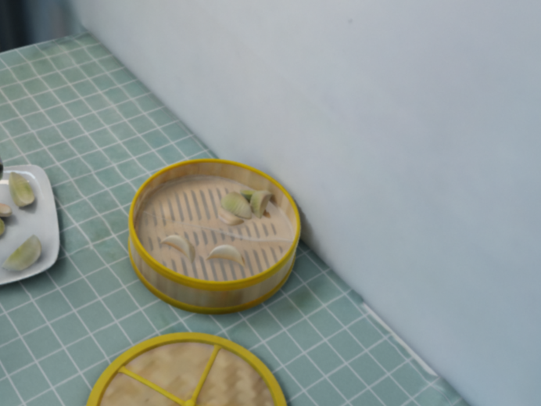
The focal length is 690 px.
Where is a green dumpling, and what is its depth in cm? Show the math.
Pixel: (23, 254)
Edge pixels: (10, 270), (39, 241)
Apparent span = √((39 - 10)² + (270 - 241)²) = 41 px
Physical span ≈ 5.7 cm
Distance from the camera = focal length × physical span / apparent span = 690 × 5.7 / 41 = 95.9 cm
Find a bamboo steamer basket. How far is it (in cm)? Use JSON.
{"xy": [206, 303], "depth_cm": 97.9}
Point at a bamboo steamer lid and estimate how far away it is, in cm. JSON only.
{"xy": [188, 390], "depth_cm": 87.3}
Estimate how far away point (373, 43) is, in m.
0.818
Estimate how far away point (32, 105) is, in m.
1.243
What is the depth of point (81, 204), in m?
1.101
